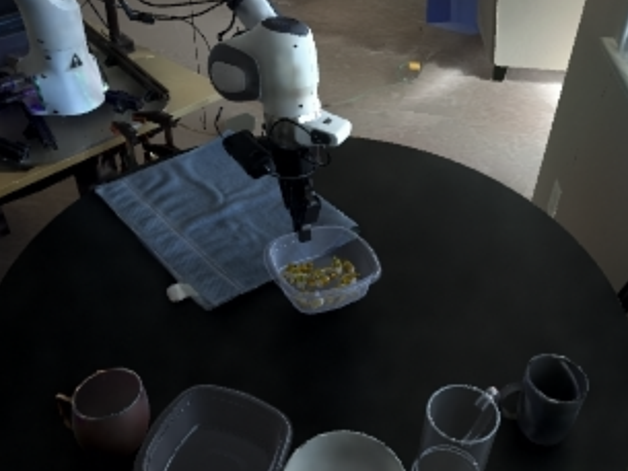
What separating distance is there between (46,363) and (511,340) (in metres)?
0.72

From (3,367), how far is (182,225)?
39.2cm

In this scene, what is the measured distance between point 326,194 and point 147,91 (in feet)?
1.85

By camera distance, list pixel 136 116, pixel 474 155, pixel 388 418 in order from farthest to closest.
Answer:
pixel 474 155
pixel 136 116
pixel 388 418

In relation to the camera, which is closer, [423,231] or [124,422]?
[124,422]

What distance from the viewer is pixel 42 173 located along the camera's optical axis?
148.0 centimetres

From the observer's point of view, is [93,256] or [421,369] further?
[93,256]

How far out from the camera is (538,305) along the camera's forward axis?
3.882ft

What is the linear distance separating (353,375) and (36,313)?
1.693 feet

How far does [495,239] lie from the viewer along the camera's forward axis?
1.32 meters

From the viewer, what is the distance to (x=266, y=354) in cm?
108.9

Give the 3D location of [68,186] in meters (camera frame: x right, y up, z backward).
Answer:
(-0.904, 0.181, -2.678)

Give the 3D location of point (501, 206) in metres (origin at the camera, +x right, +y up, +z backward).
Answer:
(0.384, 0.059, -1.399)

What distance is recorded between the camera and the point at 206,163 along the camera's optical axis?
1.47m

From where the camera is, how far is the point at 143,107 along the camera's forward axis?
1.66 m

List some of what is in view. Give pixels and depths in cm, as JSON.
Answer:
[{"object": "grey mug", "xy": [538, 412], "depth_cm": 91.8}, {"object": "copper mug", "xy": [103, 435], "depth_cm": 88.8}, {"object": "clear glass mug", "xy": [460, 445], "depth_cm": 79.2}]

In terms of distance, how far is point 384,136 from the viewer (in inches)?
118.31

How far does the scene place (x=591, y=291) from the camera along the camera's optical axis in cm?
121.4
